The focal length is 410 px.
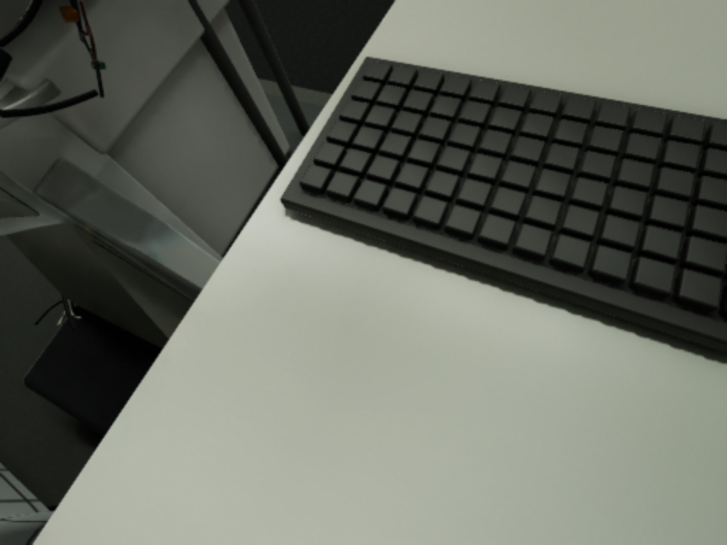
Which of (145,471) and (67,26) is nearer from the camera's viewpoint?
(145,471)

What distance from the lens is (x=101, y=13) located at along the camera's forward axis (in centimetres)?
50.3

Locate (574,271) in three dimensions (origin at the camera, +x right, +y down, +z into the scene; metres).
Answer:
(0.107, 0.000, 0.208)

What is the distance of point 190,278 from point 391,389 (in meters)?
0.560

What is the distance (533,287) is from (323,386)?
4.84 inches

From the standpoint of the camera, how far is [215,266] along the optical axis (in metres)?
0.711

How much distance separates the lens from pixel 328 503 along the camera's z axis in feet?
0.636

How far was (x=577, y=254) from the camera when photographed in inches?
8.11

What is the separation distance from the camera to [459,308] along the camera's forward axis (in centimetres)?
22.3

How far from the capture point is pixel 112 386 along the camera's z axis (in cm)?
85.4

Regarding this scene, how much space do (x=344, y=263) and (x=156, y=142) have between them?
0.554 metres

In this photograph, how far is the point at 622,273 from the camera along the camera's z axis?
0.651ft

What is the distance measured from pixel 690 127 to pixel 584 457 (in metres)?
0.187

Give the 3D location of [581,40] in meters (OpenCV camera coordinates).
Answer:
(0.153, -0.163, 0.288)

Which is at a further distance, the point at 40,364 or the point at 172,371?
the point at 40,364

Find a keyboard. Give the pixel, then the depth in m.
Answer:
(391,139), 0.257 m

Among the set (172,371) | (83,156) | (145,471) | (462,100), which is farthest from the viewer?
(83,156)

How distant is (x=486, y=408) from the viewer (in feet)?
0.655
